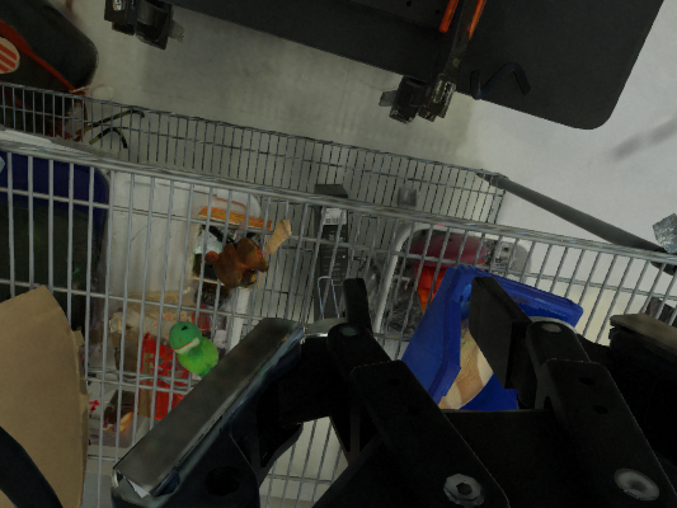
**Find the depth of the point at 565,106. Measure in m.**
0.455 m

**Looking at this photo, what's the depth of the point at 619,447? Measure in m.**
0.080 m

**Let me know the depth of the brown toy seen at 252,257. Measure in m.**
0.485 m

**I want the one farther from the camera, the point at 374,479 or the point at 295,0.**
the point at 295,0

**Okay, the point at 236,431 versus the point at 291,408: which one's closer to the camera?**
the point at 236,431

